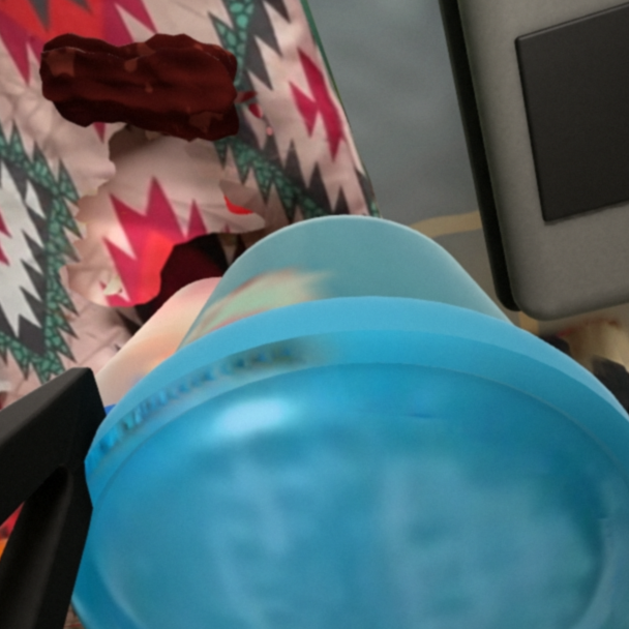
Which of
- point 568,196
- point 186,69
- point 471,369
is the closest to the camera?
point 471,369

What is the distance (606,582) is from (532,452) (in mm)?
35

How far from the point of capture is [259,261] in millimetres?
131

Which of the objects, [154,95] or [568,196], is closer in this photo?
[154,95]

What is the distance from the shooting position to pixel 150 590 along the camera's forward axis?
0.10 meters

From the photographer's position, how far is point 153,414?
3.16 inches

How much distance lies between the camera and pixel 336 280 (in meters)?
0.10

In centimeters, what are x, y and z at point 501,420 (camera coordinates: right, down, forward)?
(2.7, 1.5, 8.3)

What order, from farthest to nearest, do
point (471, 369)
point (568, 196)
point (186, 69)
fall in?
point (568, 196)
point (186, 69)
point (471, 369)

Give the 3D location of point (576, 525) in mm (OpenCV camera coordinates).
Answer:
(43, 34, 93)

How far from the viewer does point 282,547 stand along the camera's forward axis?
0.09 m

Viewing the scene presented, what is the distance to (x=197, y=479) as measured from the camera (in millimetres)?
88

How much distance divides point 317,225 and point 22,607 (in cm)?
10.0

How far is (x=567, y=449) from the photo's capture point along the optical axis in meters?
0.09

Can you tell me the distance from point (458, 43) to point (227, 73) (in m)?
0.49

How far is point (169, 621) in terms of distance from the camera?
10.4cm

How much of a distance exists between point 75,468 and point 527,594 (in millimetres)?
80

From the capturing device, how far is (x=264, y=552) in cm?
9.5

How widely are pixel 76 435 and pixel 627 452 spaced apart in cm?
8.1

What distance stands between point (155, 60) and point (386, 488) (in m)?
0.27

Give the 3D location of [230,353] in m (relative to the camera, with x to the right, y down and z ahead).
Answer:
(-0.011, 0.005, 0.077)

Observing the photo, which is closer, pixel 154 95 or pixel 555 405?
pixel 555 405

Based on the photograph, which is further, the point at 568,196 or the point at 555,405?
the point at 568,196
